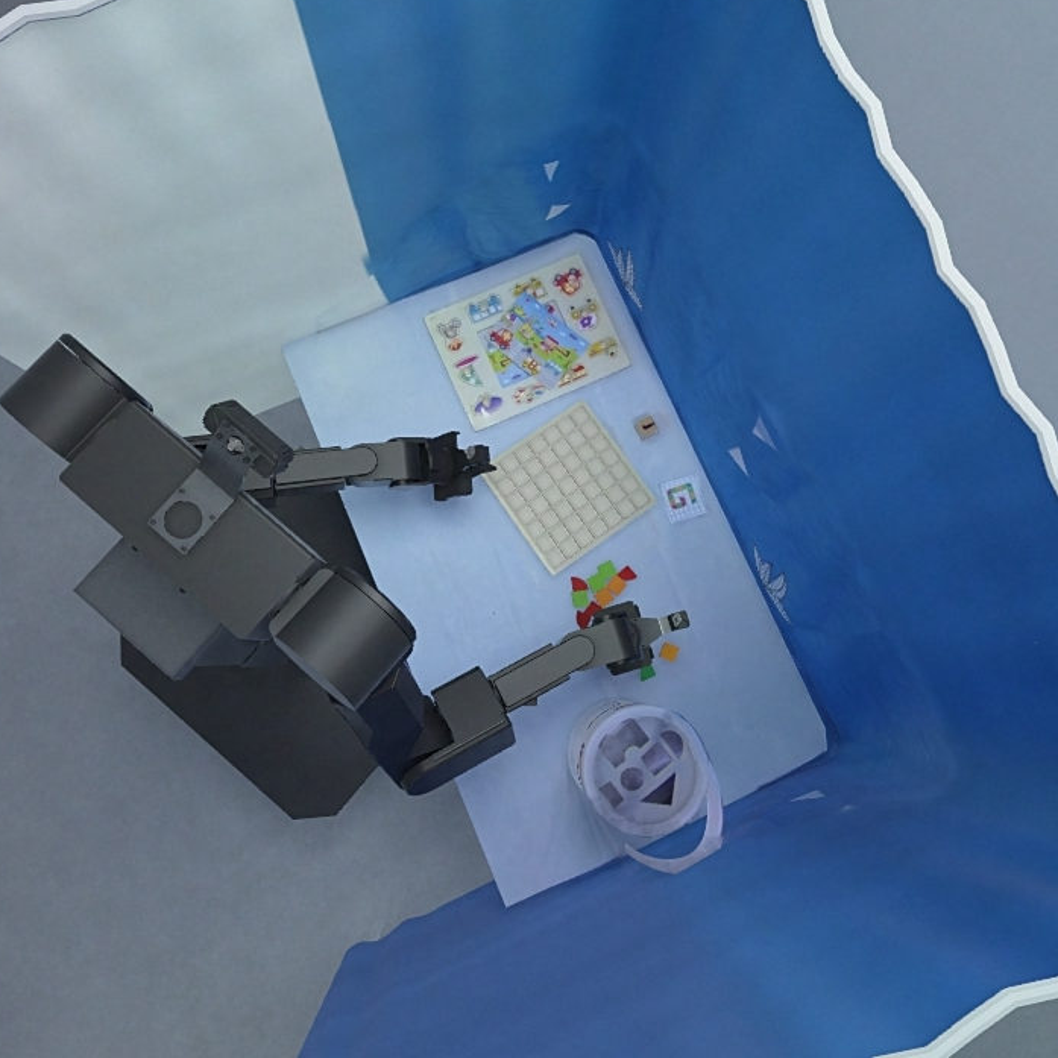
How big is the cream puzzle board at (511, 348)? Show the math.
Actual size ≈ 29.4 cm
Opposite edges: (449, 375), (604, 308)
Size in the image = √((604 - 449)² + (375 - 308)²) = 169 px
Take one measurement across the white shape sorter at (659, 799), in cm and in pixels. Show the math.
Actual size ≈ 23.4 cm
Opposite edges: (616, 711), (692, 865)
Size in the image = √((692 - 616)² + (865 - 711)²) = 172 px
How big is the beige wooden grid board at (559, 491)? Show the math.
Actual size ≈ 21.9 cm
Opposite edges: (514, 523), (620, 449)
Size in the image = √((620 - 514)² + (523 - 449)²) = 129 px
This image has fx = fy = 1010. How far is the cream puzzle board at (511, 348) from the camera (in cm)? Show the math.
Distance from the camera = focal length × actual size / size in the image = 1010 × 29.4 / 169 = 175.7 cm
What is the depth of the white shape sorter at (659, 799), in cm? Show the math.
Distance from the camera = focal length × actual size / size in the image = 1010 × 23.4 / 172 = 137.4 cm
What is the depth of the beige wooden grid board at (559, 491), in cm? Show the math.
Distance from the camera = focal length × actual size / size in the image = 1010 × 21.9 / 129 = 171.5 cm
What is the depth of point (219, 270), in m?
1.39
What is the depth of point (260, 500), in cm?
146.0
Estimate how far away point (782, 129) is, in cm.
99.3
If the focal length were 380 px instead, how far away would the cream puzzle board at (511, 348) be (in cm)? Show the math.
Distance from the camera = focal length × actual size / size in the image = 380 × 29.4 / 169 = 66.1 cm
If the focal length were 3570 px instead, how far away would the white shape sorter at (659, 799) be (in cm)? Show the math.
Distance from the camera = focal length × actual size / size in the image = 3570 × 23.4 / 172 = 485.7 cm
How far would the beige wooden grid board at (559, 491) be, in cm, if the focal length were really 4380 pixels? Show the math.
Distance from the camera = focal length × actual size / size in the image = 4380 × 21.9 / 129 = 743.6 cm
